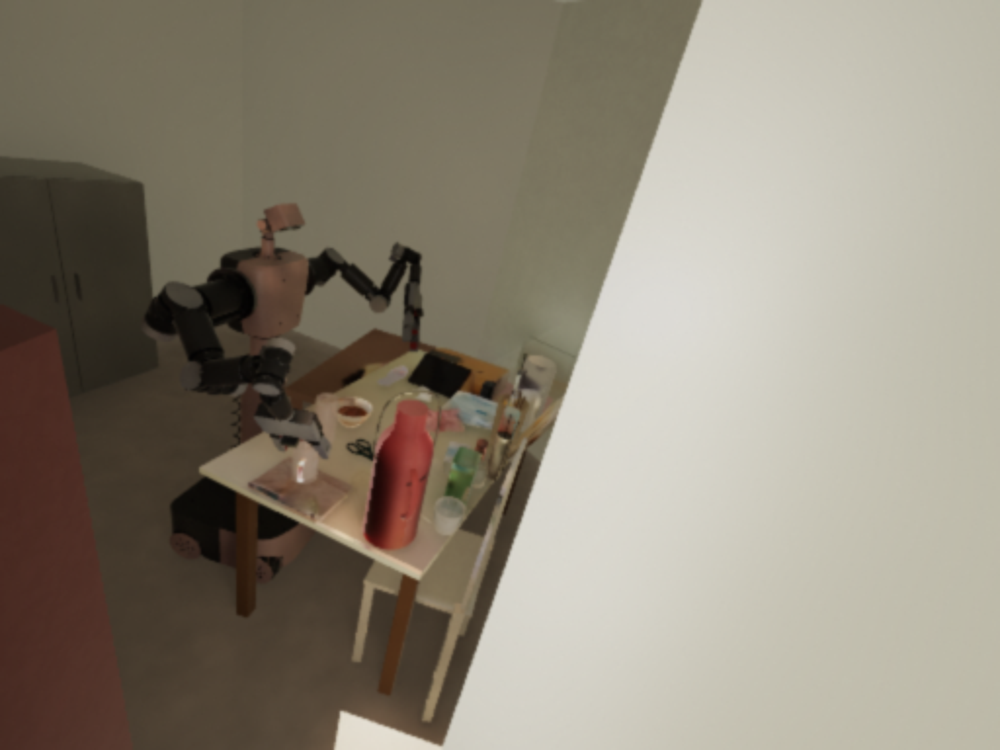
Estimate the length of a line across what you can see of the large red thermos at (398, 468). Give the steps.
Real span ≈ 14.7 cm
Endpoints: (373, 463), (429, 475)
Span in pixels = sqrt((429 - 373)^2 + (475 - 463)^2) = 57 px
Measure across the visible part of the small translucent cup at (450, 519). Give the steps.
Real span ≈ 11.4 cm
Endpoints: (450, 496), (450, 534)
Span in pixels = 534 - 496 = 38 px
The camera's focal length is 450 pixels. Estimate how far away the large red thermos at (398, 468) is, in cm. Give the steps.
Depth = focal length * real span / span in pixels = 450 * 14.7 / 57 = 116.1 cm
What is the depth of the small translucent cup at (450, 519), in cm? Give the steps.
Depth = focal length * real span / span in pixels = 450 * 11.4 / 38 = 135.0 cm
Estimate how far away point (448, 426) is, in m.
1.86
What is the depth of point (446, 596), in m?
1.50
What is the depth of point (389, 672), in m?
1.54
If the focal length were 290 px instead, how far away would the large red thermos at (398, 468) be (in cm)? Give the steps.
Depth = focal length * real span / span in pixels = 290 * 14.7 / 57 = 74.8 cm
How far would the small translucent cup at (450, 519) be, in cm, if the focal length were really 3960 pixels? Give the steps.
Depth = focal length * real span / span in pixels = 3960 * 11.4 / 38 = 1188.0 cm
